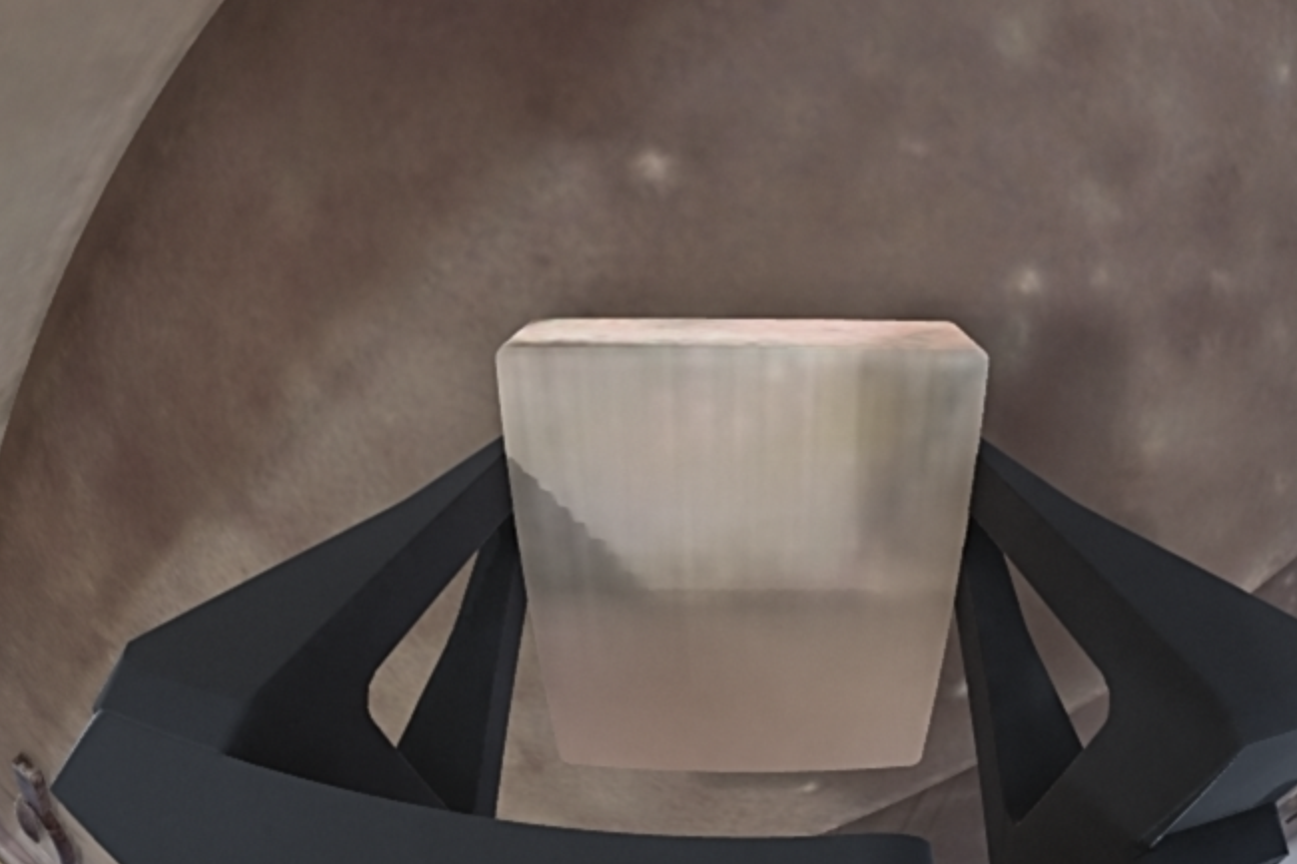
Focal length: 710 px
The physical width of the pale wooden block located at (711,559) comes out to 7.0 centimeters.
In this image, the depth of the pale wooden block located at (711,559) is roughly 10.6 centimeters.
